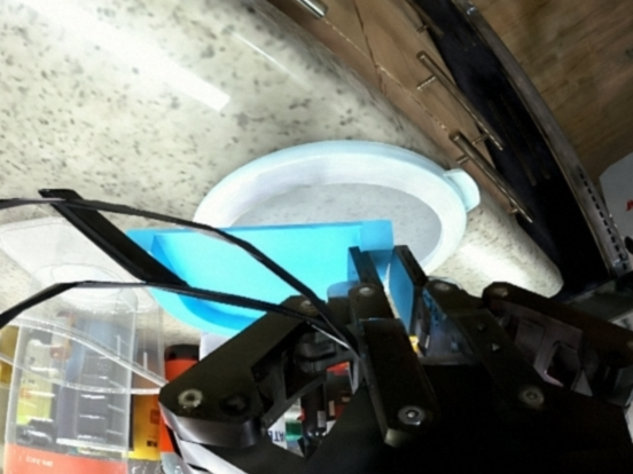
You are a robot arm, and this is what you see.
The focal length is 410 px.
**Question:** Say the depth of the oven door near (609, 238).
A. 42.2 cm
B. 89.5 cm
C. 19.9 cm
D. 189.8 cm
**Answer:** A

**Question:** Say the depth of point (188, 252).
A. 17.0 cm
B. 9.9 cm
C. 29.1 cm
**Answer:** A

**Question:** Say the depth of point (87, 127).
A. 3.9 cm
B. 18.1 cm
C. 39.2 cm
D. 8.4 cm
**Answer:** B

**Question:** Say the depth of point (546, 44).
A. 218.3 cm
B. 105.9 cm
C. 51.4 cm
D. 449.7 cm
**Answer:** B

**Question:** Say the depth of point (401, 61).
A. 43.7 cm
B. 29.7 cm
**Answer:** A

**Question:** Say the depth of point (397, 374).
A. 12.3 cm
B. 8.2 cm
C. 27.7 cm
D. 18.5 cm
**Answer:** B

